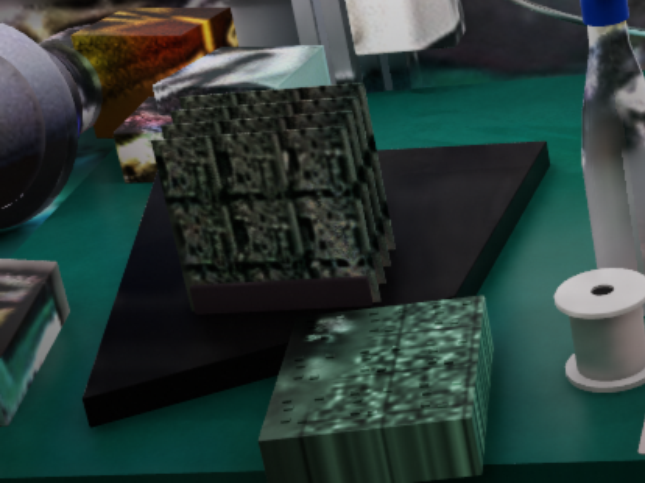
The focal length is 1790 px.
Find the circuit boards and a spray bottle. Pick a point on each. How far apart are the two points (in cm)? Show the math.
Circuit boards: at (281, 222), depth ~ 131.1 cm
Spray bottle: at (619, 158), depth ~ 124.4 cm
Gap across the image ~ 24.8 cm
Depth gap = 131.1 - 124.4 = 6.7 cm
Distance = sqrt(gap across the image**2 + depth gap**2) = sqrt(24.8**2 + 6.7**2) = 25.7 cm
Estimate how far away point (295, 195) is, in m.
1.301
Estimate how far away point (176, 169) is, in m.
1.311
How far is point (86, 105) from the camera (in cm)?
174.8
